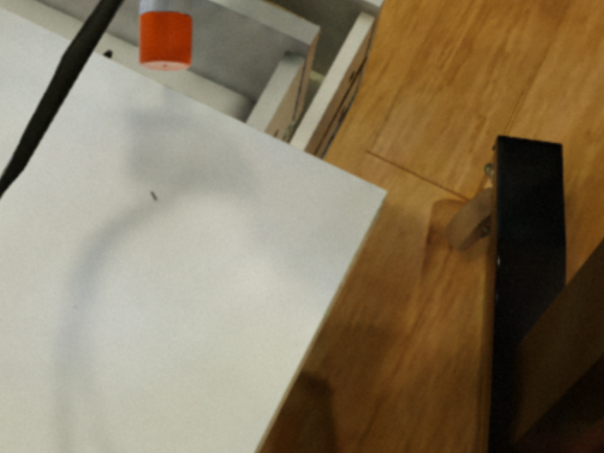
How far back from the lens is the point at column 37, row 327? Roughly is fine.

65 cm

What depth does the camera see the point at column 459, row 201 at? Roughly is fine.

154 cm

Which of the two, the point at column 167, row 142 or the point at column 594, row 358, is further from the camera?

the point at column 594, row 358

